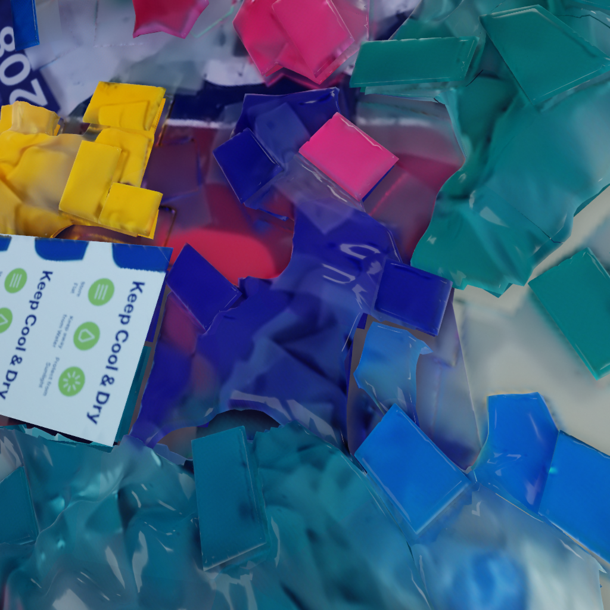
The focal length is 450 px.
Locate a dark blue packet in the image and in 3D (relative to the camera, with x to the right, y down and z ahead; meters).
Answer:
(398, 298), at (0.056, -0.004, 0.272)

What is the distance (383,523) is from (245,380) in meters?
0.112

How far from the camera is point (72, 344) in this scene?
0.324 meters

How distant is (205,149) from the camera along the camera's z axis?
0.347 metres

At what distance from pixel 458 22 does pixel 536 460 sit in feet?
0.897

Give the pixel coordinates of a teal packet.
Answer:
[224,488]

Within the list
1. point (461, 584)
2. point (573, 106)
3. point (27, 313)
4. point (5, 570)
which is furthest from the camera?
point (27, 313)

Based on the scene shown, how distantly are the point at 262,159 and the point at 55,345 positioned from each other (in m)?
0.199

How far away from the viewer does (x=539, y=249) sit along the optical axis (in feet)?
0.879

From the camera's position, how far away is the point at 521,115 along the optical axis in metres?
0.271

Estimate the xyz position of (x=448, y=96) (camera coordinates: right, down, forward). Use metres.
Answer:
(0.092, -0.134, 0.291)

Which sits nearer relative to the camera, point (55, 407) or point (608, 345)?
point (608, 345)

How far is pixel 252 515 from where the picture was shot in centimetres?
25.7

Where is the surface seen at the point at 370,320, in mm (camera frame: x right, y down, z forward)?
(42, 10, 291)

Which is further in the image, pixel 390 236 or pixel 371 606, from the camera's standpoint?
pixel 390 236

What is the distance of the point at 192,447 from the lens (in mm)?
283

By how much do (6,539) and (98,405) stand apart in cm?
10.9

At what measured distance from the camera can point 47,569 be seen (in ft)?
0.910

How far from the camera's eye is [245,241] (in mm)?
324
